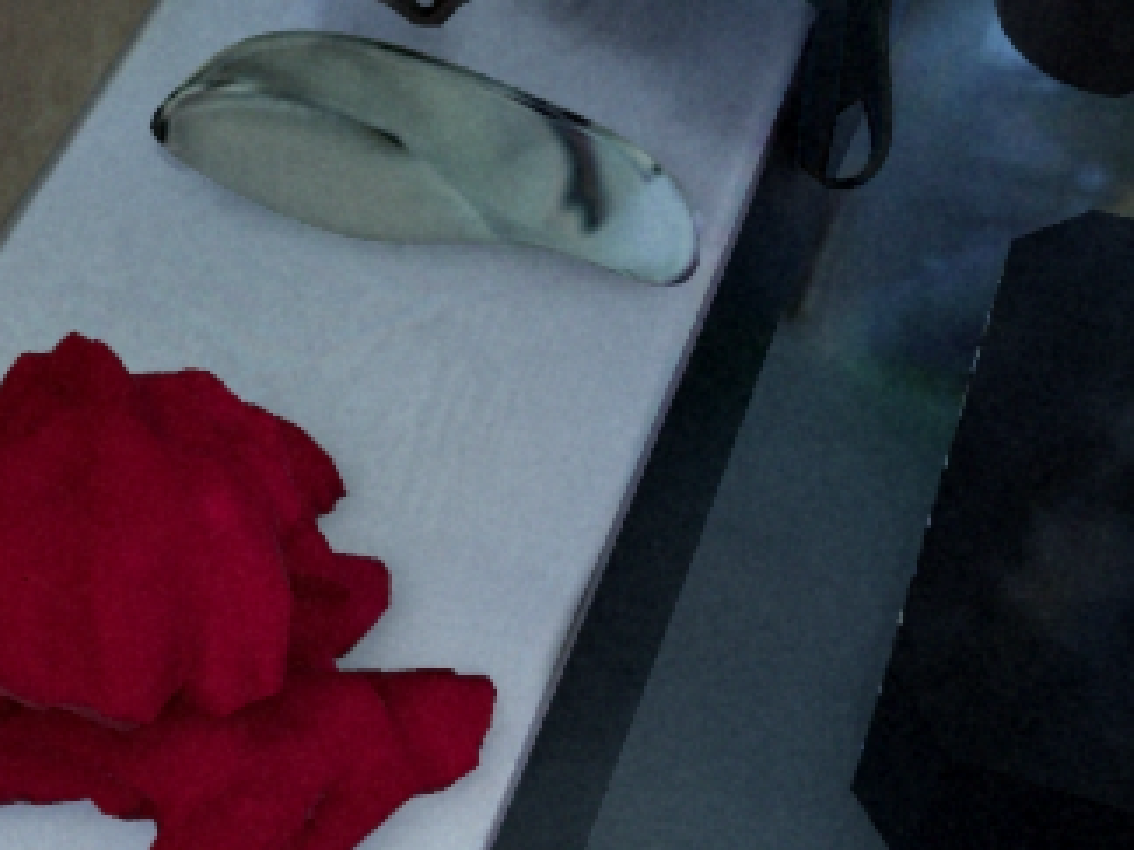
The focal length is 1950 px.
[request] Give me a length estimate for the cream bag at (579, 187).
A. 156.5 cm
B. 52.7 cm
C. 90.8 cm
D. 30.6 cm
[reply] D.
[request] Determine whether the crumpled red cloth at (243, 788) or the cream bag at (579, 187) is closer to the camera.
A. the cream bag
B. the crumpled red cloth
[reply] B.
